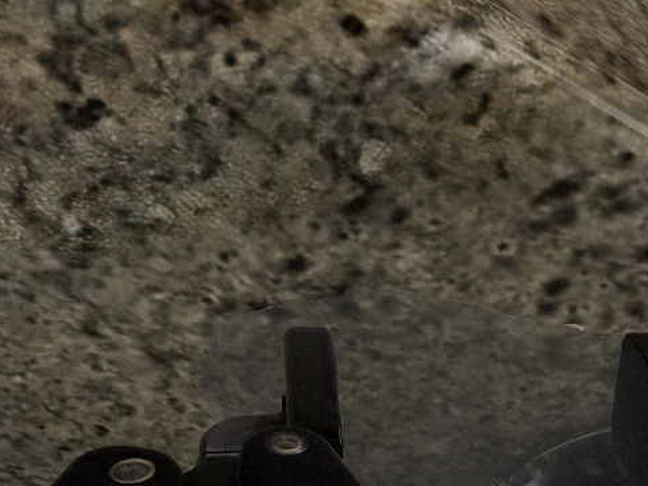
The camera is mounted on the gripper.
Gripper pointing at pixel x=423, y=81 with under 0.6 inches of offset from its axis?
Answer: No
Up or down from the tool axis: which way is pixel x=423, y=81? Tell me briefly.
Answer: Go up.
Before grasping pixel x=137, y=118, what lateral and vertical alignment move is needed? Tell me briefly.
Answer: 3.1 inches left and 0.7 inches up, roughly.
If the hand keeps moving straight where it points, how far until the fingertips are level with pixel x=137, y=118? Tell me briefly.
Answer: About 5.9 inches.
